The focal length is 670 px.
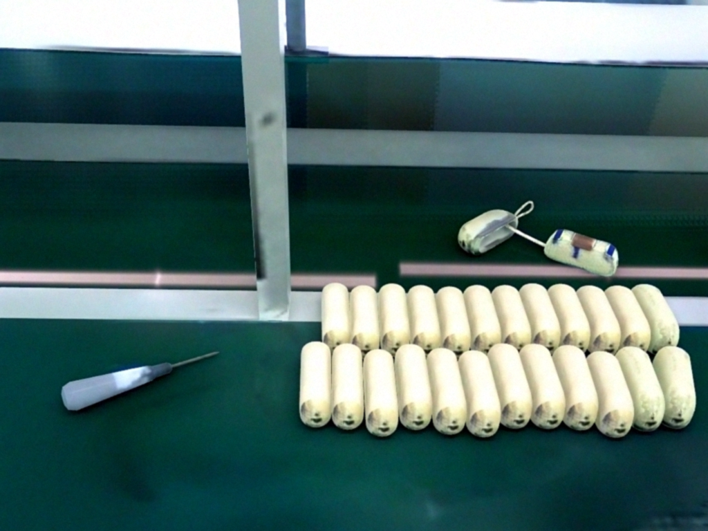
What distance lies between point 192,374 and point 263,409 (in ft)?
0.29

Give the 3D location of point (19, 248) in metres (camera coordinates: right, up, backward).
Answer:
(-0.427, 0.022, -0.861)

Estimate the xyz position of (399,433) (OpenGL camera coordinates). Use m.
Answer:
(0.044, -0.163, -0.653)

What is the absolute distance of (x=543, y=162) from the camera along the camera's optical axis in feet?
3.50

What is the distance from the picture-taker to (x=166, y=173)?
101.2 centimetres

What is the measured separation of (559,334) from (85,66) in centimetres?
104.9

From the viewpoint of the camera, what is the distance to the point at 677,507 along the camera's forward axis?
23.61 inches

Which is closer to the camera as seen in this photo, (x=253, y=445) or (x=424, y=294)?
(x=253, y=445)

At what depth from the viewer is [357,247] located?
34.85 inches

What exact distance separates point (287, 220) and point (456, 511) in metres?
0.34

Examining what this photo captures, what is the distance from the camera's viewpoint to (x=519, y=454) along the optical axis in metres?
0.64

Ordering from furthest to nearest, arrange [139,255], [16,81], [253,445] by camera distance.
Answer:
[16,81] → [139,255] → [253,445]

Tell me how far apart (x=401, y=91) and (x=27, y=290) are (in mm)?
753

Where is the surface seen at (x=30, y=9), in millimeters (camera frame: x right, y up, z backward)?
(-739, 584, -1537)

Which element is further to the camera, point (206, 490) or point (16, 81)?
point (16, 81)

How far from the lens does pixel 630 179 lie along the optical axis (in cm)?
104.0

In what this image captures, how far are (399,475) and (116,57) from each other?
107.9 centimetres

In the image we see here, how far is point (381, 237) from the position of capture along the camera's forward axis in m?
0.90

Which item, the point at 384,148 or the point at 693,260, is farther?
the point at 384,148

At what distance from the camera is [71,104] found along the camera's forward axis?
1.18 meters

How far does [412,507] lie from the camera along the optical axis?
592mm

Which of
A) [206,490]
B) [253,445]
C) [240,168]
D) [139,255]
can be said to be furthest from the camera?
[240,168]

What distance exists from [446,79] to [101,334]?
0.85 m
